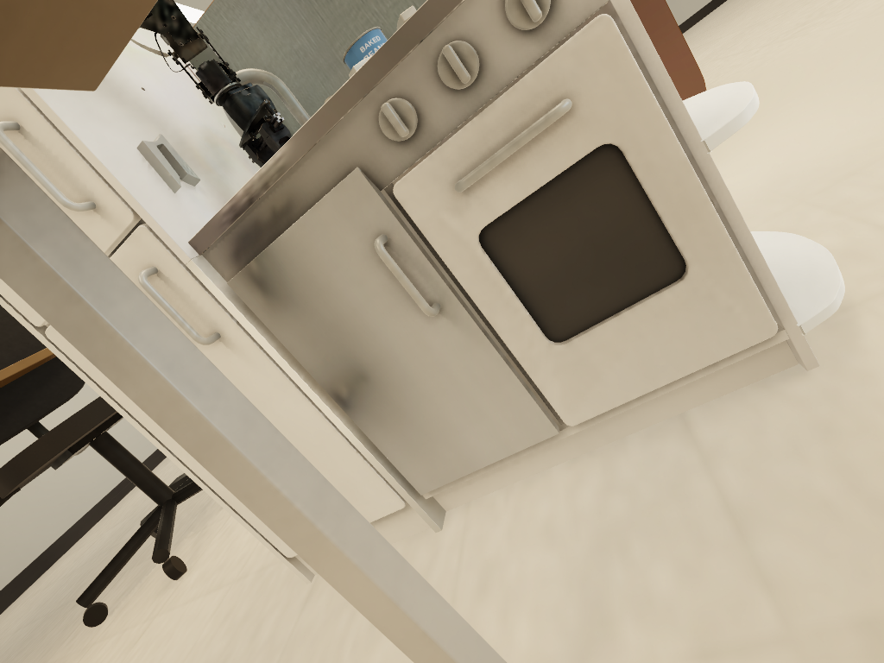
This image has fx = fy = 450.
Input: Does the oven knob at (462, 75) surpass 2 inches in width?
Output: No.
Input: real length of the oven door at (601, 286)? (in inches)
Output: About 13.2 inches.
Input: The cupboard door at (374, 328) — how long is it? (in inches)
Output: About 14.6 inches.
Input: When you look at this picture and think about how far things are from the camera, which would you say is nearer, the cupboard door at (374, 328) or the spout at (293, 108)?
Output: The cupboard door.
